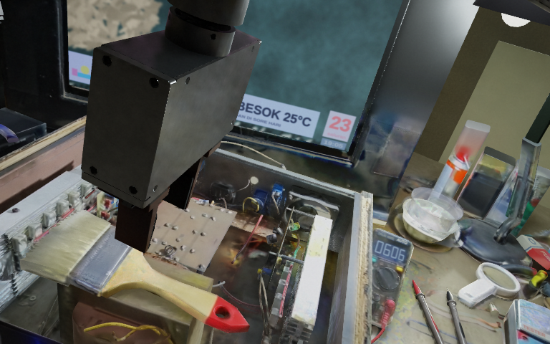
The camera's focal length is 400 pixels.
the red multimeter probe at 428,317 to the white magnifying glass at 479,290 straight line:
131mm
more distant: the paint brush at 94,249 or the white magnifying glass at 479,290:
the white magnifying glass
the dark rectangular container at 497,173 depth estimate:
854mm
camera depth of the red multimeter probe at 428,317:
592mm
